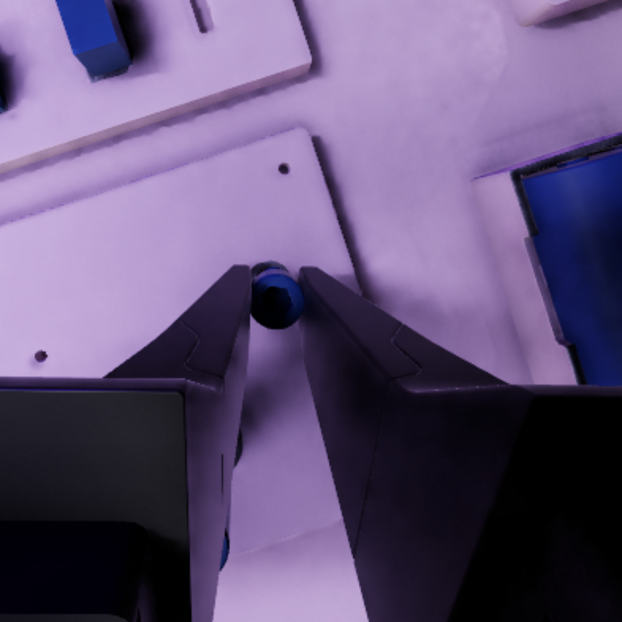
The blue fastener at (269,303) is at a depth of 10 centimeters.
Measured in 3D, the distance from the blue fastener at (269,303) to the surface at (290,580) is 10 centimeters.
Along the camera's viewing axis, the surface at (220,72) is 11 centimeters out.
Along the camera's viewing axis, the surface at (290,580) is 15 centimeters out.
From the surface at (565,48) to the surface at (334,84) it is 7 centimeters.
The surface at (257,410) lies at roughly 13 centimeters from the camera.
